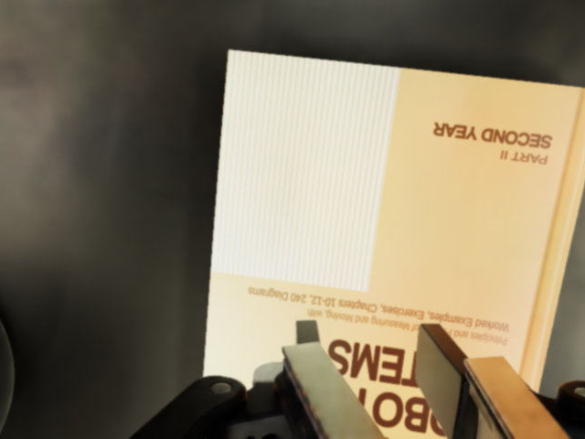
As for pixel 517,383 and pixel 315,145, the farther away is pixel 315,145.
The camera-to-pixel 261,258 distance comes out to 27 centimetres.
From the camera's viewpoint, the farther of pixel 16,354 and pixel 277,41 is pixel 16,354.
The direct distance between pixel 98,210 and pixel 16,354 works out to 12 centimetres.
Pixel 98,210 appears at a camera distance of 32 centimetres.
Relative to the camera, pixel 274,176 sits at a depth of 26 centimetres.
